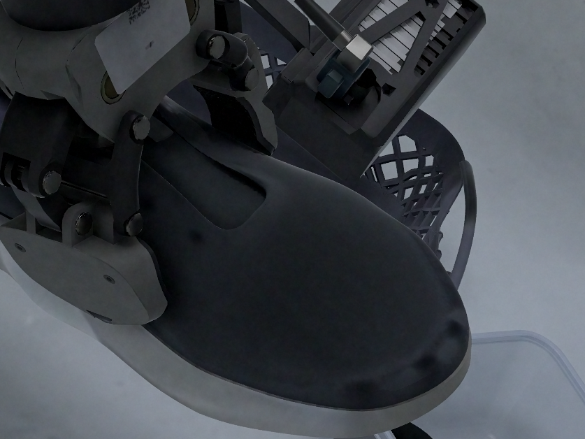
How far into the scene is point [219, 321], counting from the camera? Tell me briefly. I'd estimate 77.6 cm.
What's the range from the camera to point [64, 363]? Tell me briefly. The depth is 101.6 cm.
Report the depth value at point [423, 124]. Tell me briefly. Its depth is about 117.9 cm.
